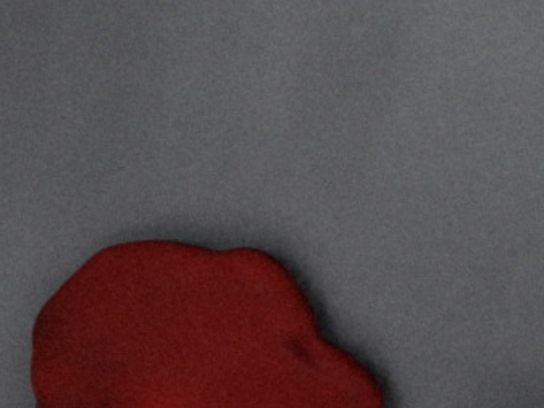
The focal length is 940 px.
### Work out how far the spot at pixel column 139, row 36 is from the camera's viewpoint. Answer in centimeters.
19.3

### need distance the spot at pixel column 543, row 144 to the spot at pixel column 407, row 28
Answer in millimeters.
33

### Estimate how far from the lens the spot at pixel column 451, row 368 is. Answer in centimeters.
18.9

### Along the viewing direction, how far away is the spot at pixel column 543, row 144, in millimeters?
172

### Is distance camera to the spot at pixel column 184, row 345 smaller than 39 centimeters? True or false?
true

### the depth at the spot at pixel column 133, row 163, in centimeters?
20.1

